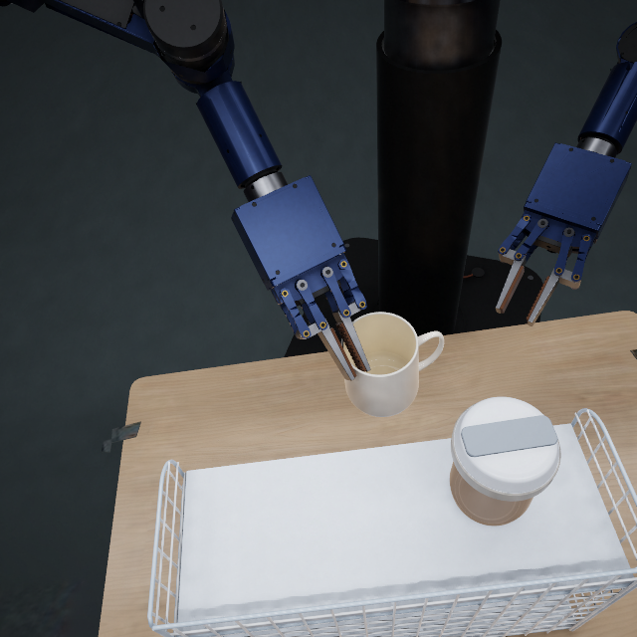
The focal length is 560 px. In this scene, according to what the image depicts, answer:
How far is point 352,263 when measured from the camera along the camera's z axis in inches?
51.86

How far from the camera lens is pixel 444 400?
2.662 ft

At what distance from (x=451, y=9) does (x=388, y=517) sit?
0.546 meters

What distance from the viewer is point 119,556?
0.716 meters

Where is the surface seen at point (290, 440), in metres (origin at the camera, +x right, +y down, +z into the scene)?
(-0.040, 0.172, 0.795)

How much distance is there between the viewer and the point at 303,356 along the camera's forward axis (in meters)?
0.881

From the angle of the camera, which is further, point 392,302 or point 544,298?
point 392,302

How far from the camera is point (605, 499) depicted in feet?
2.316

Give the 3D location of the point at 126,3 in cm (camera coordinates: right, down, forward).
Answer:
(-16.2, -26.6, 47.7)

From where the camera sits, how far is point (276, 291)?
1.760ft

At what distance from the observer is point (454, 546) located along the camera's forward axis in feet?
1.620

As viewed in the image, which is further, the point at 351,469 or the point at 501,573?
the point at 351,469

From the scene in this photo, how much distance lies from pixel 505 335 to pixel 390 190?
285 mm

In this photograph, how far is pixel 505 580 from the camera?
473 mm

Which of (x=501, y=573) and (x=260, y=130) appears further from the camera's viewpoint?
(x=260, y=130)

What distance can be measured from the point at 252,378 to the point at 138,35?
1.676ft

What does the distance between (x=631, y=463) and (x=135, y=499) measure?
0.655 m
